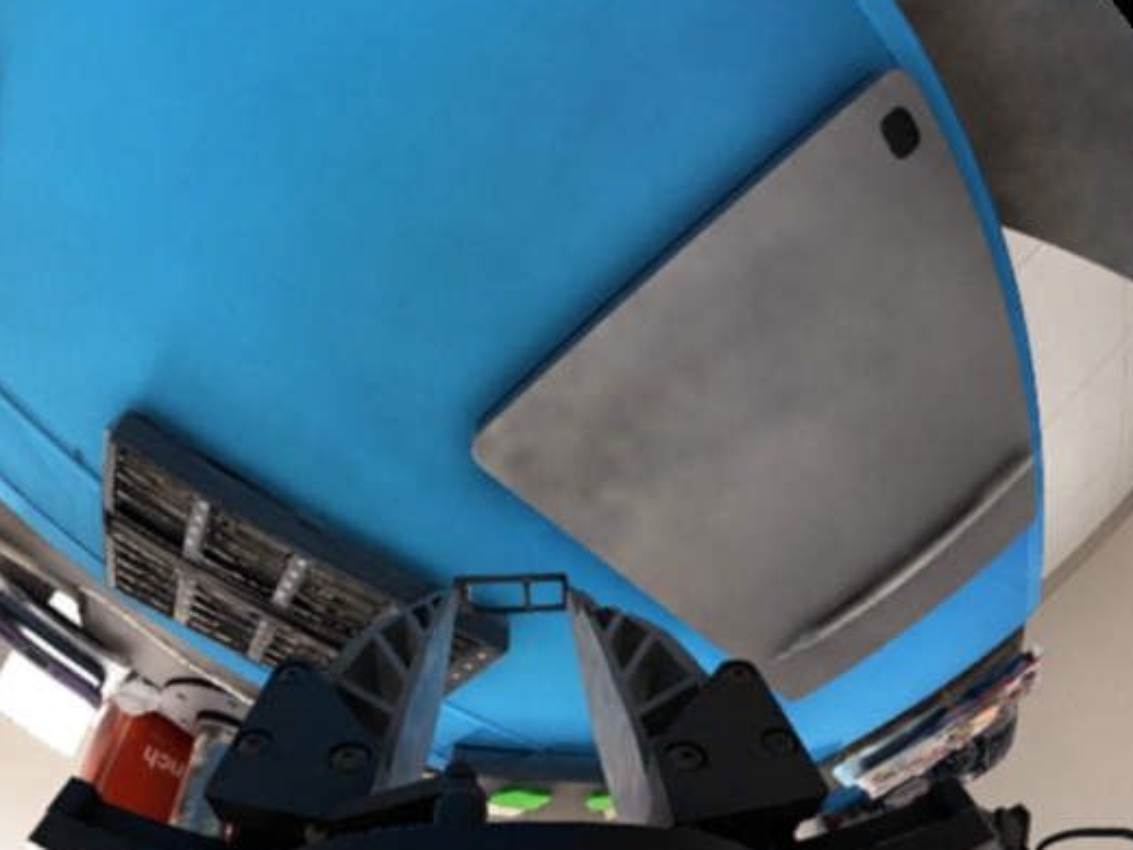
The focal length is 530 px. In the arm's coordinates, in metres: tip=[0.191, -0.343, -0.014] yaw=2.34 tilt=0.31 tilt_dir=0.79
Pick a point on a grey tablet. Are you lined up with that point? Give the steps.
Grey tablet: pixel (715, 415)
Spot straight below the gripper: (510, 514)
Error right in the picture: about 0.057 m
Error up in the picture: about 0.043 m
Picture right, in the arm's axes = (cos(yaw), sin(yaw)) = (cos(2.34), sin(2.34)) = (-0.696, 0.718)
Picture up, in the arm's axes = (-sin(yaw), cos(yaw)) = (-0.718, -0.696)
Move = error right * picture right + error up * picture up = 0.057 * (-0.696, 0.718) + 0.043 * (-0.718, -0.696) = (-0.071, 0.011) m
Target = tip + move = (0.191, -0.343) + (-0.071, 0.011) = (0.120, -0.332) m
Distance to move = sqrt((-0.071)^2 + 0.011^2) = 0.072 m
Lined up (within 0.02 m)? 0.072 >= 0.02, so no
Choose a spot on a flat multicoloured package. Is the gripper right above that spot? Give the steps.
Flat multicoloured package: pixel (900, 766)
Spot straight below the gripper: (510, 514)
Error right in the picture: about 0.315 m
Error up in the picture: about -0.249 m
Picture right, in the arm's axes = (cos(yaw), sin(yaw)) = (cos(2.34), sin(2.34)) = (-0.696, 0.718)
Picture up, in the arm's axes = (-sin(yaw), cos(yaw)) = (-0.718, -0.696)
Move = error right * picture right + error up * picture up = 0.315 * (-0.696, 0.718) + (-0.249) * (-0.718, -0.696) = (-0.040, 0.399) m
Target = tip + move = (0.191, -0.343) + (-0.040, 0.399) = (0.151, 0.056) m
Distance to move = sqrt((-0.040)^2 + 0.399^2) = 0.401 m
Lined up (within 0.02 m)? 0.401 >= 0.02, so no
